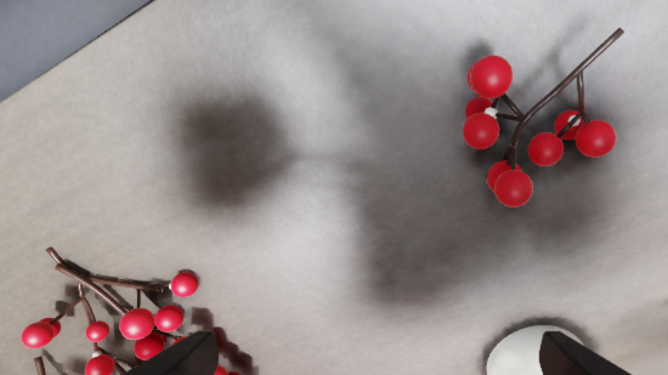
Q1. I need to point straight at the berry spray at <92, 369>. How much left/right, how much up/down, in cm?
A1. left 13.8 cm and down 7.9 cm

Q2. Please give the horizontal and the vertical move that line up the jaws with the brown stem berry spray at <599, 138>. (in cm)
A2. right 7.6 cm and up 3.7 cm

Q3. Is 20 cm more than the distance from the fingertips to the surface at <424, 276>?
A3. yes

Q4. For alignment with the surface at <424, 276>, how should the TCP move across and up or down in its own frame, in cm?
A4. right 2.1 cm and down 4.3 cm

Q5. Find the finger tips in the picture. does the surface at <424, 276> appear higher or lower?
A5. higher

